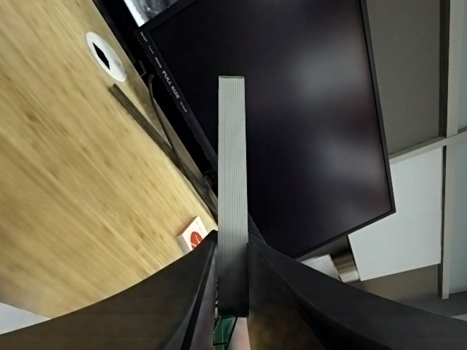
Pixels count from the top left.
**Question:** Robot, is point (35, 62) under 10 in from your finger tips? (yes/no)
**Answer:** no

**Question:** What distance is point (54, 151) from the robot's fingertips in inches? Leave out the unit.
**Answer:** 9.9

